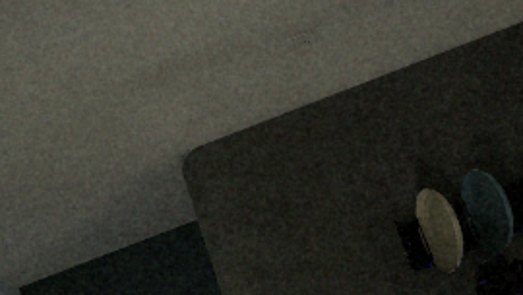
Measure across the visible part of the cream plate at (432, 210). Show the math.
Actual size: about 19.3 cm
Opposite edges: (426, 188), (453, 269)
Apparent size = sqrt((453 - 426)^2 + (269 - 188)^2) = 85 px
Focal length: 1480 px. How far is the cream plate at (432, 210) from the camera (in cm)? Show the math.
Depth = focal length * actual size / apparent size = 1480 * 19.3 / 85 = 336.0 cm
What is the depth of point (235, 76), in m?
3.296
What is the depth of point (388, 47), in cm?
347.4
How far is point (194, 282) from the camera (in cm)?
434.3
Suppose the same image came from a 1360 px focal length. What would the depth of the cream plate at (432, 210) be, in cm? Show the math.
Depth = focal length * actual size / apparent size = 1360 * 19.3 / 85 = 308.8 cm
